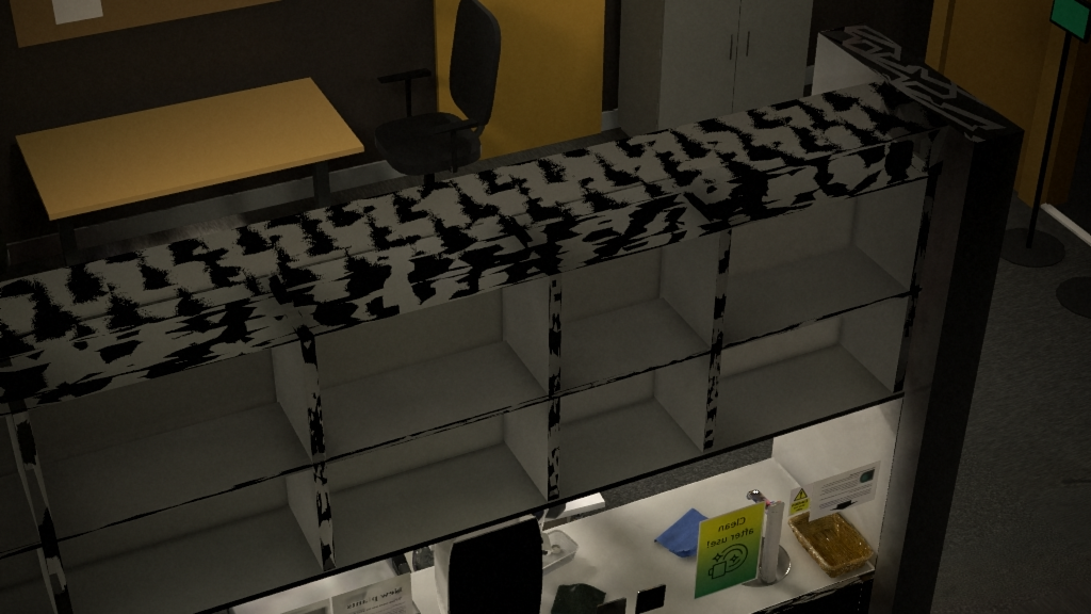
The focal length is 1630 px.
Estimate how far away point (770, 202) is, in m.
3.873
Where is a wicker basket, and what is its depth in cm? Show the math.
Pixel: (836, 558)
Endpoints: (805, 512), (856, 569)
Size in the image = √((856 − 805)² + (569 − 512)²) = 76 px
Real size ≈ 23.9 cm
Depth = focal length × real size / size in the image = 1630 × 23.9 / 76 = 512.6 cm
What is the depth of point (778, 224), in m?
4.301
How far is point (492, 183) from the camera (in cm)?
375.4
